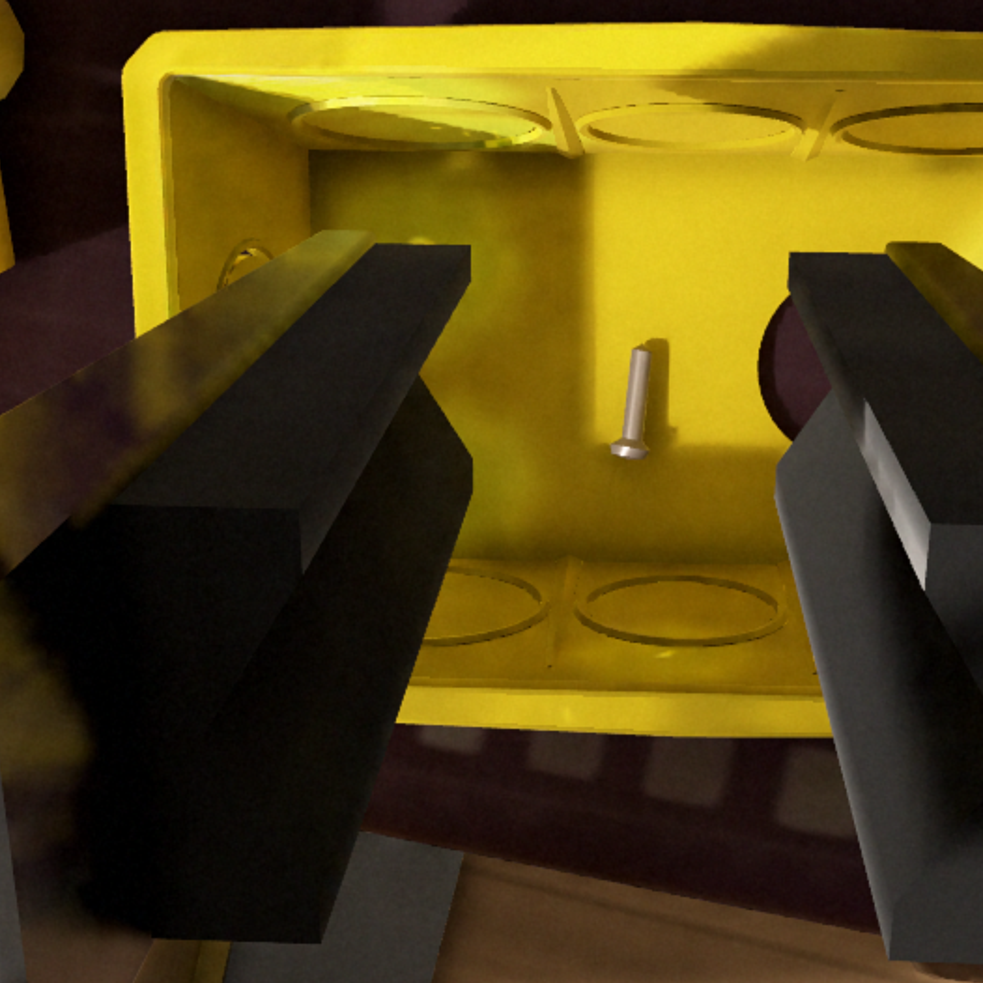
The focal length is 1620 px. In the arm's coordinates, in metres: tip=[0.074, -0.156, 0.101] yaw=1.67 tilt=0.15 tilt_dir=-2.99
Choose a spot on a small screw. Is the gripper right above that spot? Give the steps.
Small screw: at (640, 376)
Where the gripper would land: (634, 331)
Error right in the image ≈ 0.001 m
Error up in the image ≈ -0.005 m
Image right, in the arm's axes = (cos(yaw), sin(yaw)) = (cos(1.67), sin(1.67)) = (-0.099, 0.995)
Image up, in the arm's axes = (-sin(yaw), cos(yaw)) = (-0.995, -0.099)
Move = error right × image right + error up × image up = 0.001 × (-0.099, 0.995) + (-0.005) × (-0.995, -0.099) = (0.005, 0.001) m
Goal = tip + move = (0.074, -0.156) + (0.005, 0.001) = (0.079, -0.155) m
Length of the move = √(0.005² + 0.001²) = 0.005 m
Lined up (within 0.02 m)? 0.005 < 0.02, so yes
